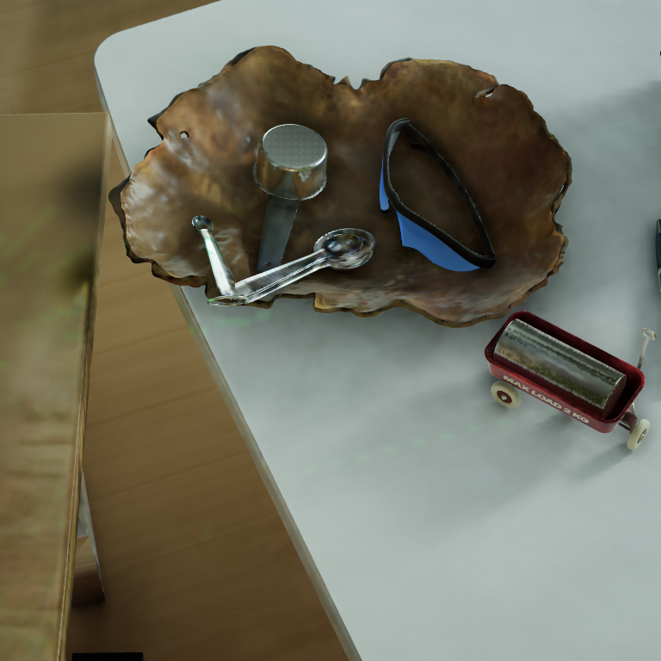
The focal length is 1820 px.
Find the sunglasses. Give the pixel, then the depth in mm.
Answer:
[424, 232], 1245 mm

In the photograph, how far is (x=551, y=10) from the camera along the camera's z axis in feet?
4.679

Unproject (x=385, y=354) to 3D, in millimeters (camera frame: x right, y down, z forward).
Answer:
(37, 16, 1236)

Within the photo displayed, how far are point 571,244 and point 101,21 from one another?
132.3 cm

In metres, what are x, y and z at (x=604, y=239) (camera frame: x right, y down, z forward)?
(0.195, -0.065, 1.291)

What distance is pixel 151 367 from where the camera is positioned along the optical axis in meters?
2.130

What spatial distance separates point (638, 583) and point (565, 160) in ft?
1.015

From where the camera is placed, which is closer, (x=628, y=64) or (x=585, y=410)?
(x=585, y=410)

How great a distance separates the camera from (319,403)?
121.4 centimetres

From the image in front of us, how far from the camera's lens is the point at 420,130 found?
1.317m

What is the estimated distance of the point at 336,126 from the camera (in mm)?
1312

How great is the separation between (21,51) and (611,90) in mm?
1249

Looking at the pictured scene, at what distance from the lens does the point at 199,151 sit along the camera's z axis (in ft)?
4.251

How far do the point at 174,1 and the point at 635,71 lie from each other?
1.216 meters

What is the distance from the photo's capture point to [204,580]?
196.4 centimetres

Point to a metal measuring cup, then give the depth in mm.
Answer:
[277,173], 1265 mm

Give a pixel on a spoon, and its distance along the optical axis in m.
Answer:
(346,254), 1.260 m

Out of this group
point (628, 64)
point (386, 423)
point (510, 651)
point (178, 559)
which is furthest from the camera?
point (178, 559)

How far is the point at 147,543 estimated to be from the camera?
199.2 centimetres

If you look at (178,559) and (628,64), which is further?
(178,559)
